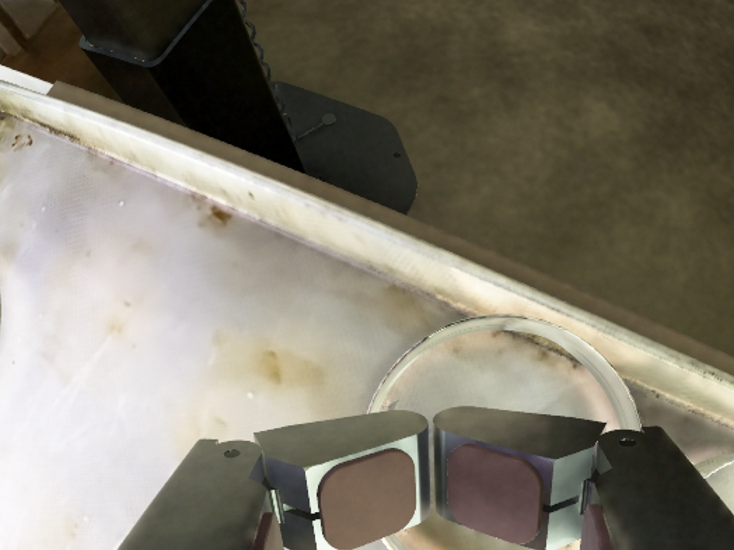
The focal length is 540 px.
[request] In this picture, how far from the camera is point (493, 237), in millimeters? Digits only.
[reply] 1225
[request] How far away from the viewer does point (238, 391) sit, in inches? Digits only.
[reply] 10.1
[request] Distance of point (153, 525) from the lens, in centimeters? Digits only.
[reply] 11.0
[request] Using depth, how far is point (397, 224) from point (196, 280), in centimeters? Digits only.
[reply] 10.9
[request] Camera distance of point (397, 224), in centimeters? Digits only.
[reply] 28.2
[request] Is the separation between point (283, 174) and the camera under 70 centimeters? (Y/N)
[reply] Y.
